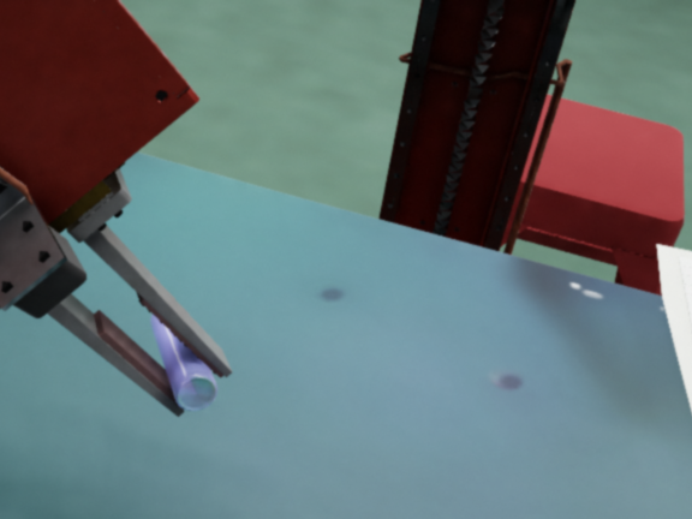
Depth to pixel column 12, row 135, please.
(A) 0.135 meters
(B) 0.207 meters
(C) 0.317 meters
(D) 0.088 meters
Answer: C
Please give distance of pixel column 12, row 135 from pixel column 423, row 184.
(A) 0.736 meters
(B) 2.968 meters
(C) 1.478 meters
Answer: A
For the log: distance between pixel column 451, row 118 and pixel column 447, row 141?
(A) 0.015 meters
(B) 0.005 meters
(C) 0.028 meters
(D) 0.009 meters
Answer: C
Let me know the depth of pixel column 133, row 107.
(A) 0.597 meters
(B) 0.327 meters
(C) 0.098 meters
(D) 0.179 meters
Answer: B
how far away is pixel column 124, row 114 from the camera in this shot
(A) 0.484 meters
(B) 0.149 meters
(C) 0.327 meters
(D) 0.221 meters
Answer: C
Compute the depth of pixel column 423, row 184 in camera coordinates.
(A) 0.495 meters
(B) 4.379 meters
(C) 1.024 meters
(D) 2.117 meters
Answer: C
